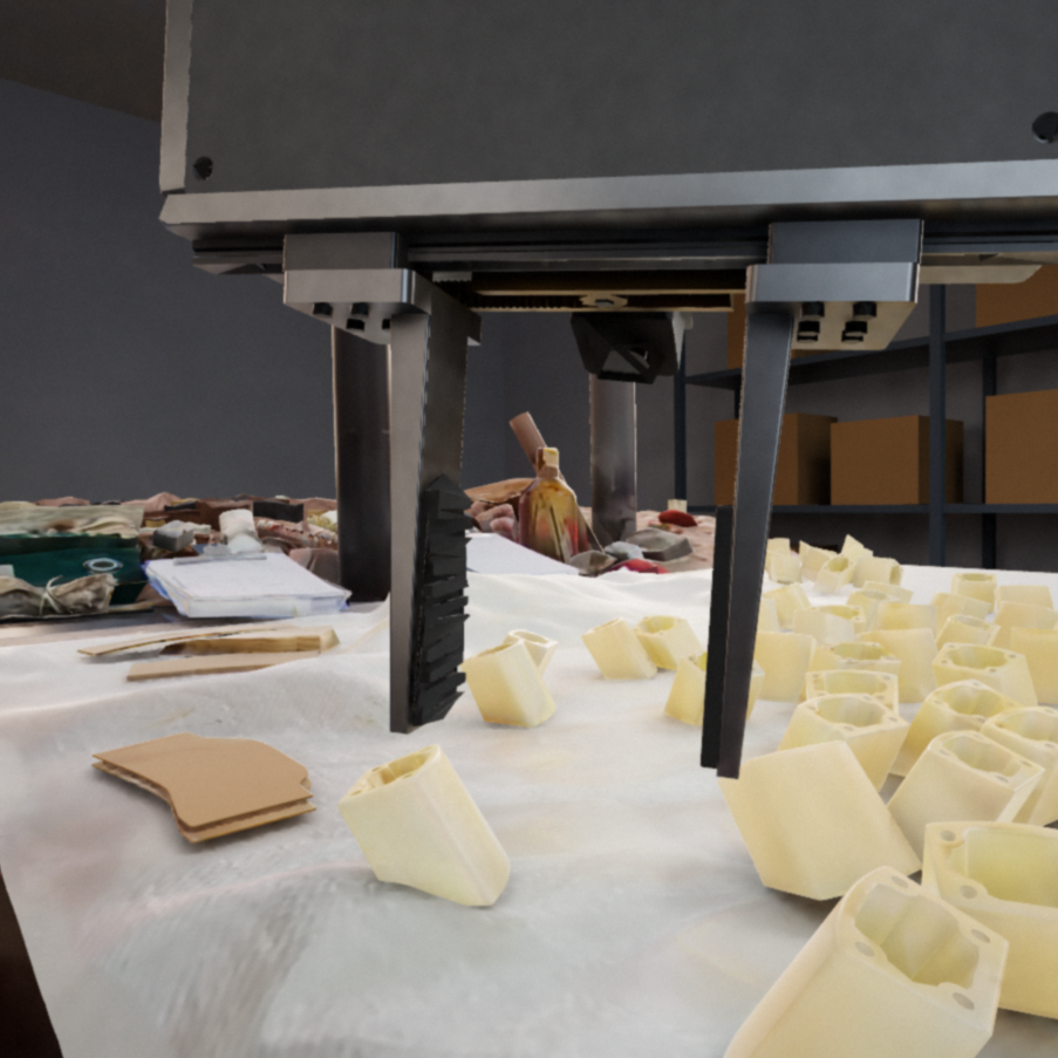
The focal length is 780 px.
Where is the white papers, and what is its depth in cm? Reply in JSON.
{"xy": [277, 589], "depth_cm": 75.7}
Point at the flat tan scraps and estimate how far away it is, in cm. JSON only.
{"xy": [204, 777], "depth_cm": 29.0}
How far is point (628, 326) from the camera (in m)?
0.179
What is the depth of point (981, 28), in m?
0.116
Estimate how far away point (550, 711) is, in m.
0.386
